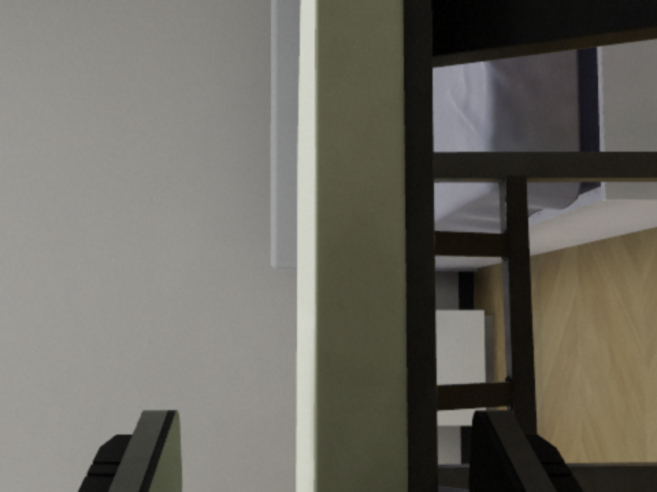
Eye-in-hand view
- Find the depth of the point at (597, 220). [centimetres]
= 161.1
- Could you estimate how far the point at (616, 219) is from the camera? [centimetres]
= 158.7
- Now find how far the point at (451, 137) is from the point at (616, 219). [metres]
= 0.368
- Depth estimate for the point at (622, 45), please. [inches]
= 48.9
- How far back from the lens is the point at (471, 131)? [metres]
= 1.361
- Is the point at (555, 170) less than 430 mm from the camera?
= No.
